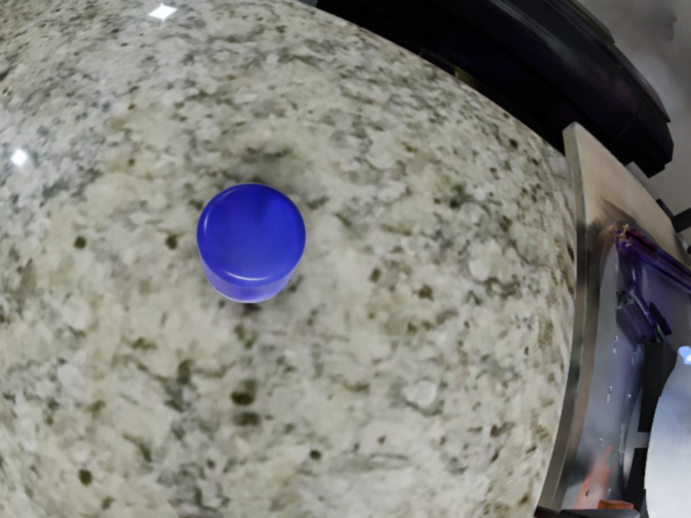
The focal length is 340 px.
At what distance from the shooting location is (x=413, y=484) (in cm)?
9.8

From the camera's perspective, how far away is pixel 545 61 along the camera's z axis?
0.818m

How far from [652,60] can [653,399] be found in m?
1.607

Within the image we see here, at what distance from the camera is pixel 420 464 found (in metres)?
0.101

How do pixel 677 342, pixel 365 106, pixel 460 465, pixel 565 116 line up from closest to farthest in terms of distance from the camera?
pixel 460 465, pixel 365 106, pixel 677 342, pixel 565 116

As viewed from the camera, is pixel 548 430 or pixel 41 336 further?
pixel 548 430

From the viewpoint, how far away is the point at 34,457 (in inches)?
2.46

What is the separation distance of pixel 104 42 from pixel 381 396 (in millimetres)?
198

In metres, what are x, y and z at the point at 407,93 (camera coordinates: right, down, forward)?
(0.031, -0.082, 0.155)

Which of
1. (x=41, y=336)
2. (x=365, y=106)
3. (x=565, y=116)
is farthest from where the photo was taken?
(x=565, y=116)

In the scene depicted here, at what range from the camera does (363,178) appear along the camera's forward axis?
0.130m

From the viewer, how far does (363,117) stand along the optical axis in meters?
0.141

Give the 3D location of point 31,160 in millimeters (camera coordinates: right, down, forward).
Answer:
(-121, -38, 89)

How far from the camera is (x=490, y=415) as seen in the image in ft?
0.377

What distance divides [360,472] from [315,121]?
131 millimetres

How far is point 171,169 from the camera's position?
0.107 m

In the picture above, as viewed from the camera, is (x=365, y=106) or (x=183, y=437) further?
(x=365, y=106)

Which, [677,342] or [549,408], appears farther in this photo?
[677,342]

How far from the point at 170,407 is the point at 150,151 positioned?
0.088 m

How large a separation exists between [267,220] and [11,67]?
6.78 inches

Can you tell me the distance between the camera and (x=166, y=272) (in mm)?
97

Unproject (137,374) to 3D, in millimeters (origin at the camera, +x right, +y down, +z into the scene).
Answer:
(-62, 34, 84)
